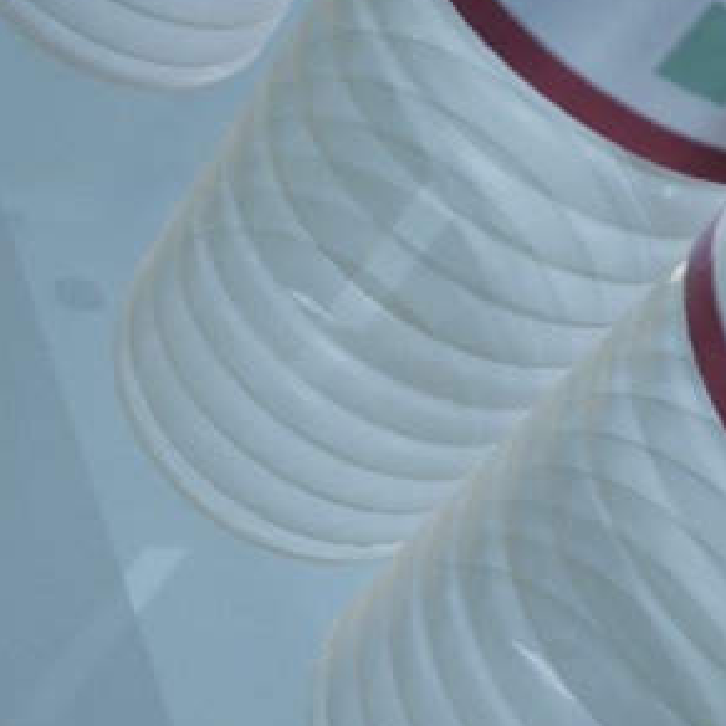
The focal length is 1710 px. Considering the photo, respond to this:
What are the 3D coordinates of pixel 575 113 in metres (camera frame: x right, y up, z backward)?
(0.024, 0.028, -0.191)

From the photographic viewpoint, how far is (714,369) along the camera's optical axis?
6.80 inches

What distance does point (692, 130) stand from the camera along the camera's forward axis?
0.626 feet

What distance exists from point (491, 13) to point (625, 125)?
0.76 inches

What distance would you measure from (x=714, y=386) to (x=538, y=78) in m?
0.042

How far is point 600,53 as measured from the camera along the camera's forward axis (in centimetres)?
18.6

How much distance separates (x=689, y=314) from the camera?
0.179 metres

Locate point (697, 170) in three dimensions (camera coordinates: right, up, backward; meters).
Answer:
(0.038, 0.022, -0.196)

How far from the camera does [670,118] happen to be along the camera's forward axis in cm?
19.0

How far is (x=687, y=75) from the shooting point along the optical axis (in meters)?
0.185

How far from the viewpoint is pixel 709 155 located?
0.637 ft

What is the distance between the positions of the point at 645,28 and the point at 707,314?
0.104ft

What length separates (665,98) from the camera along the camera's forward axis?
188 mm

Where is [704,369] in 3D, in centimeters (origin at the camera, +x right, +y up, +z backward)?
(3.5, -0.1, -17.4)

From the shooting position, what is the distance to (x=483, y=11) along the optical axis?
0.191m
